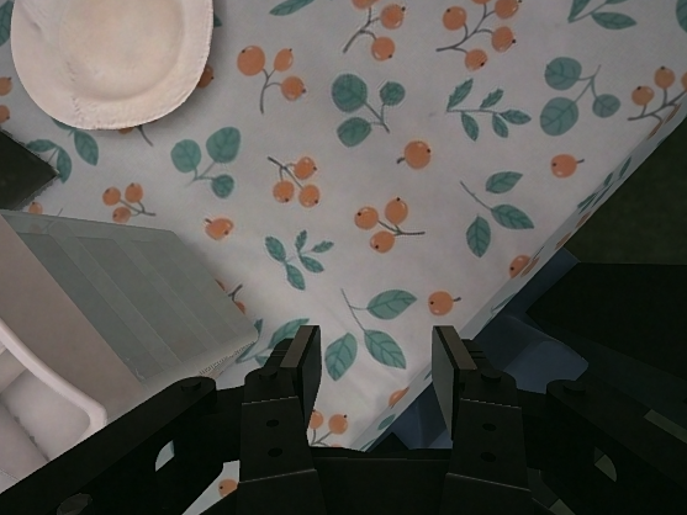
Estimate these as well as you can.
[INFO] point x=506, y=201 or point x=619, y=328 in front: point x=506, y=201
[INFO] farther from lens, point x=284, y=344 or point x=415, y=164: point x=415, y=164
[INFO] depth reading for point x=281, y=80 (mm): 405
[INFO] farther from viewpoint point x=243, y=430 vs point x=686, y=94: point x=686, y=94
